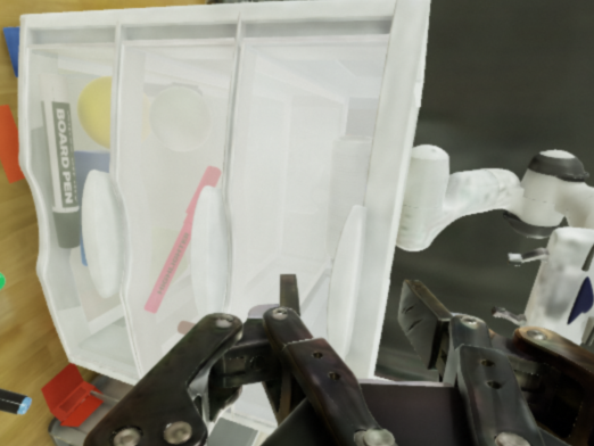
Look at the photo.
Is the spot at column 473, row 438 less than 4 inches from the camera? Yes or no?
yes
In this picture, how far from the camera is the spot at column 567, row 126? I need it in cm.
about 101.6 centimetres
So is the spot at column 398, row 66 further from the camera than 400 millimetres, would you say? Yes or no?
no
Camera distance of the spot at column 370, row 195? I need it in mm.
about 177 millimetres
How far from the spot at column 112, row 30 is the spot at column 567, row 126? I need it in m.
about 1.151 metres
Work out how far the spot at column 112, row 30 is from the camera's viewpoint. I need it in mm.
about 219 millimetres
